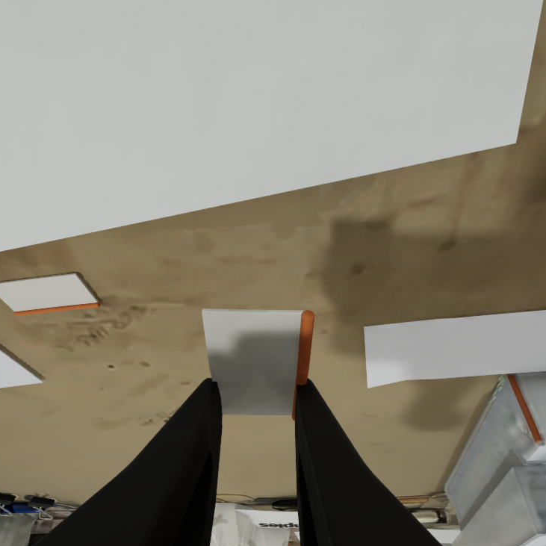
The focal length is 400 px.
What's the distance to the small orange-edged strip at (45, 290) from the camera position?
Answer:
0.168 meters
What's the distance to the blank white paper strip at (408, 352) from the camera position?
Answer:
0.199 meters
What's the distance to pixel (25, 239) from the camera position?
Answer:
0.098 meters
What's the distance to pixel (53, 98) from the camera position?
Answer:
0.072 meters
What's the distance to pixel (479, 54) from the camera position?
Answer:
0.066 meters
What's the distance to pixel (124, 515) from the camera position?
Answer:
0.047 meters
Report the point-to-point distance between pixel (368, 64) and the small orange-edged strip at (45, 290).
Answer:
0.156 meters
